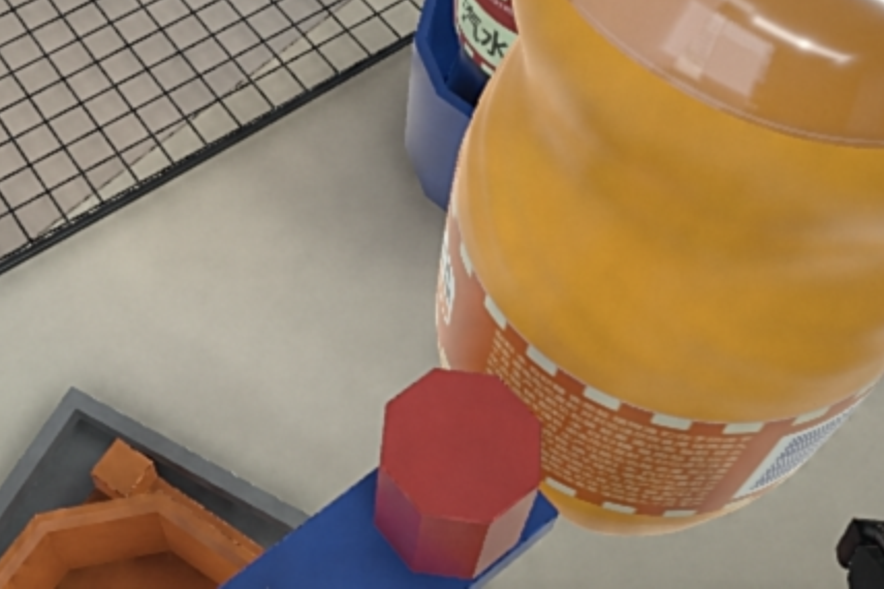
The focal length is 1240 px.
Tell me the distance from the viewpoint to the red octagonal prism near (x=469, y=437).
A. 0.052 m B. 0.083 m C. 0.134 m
C.
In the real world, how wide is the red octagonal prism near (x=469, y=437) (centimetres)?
1.7 cm
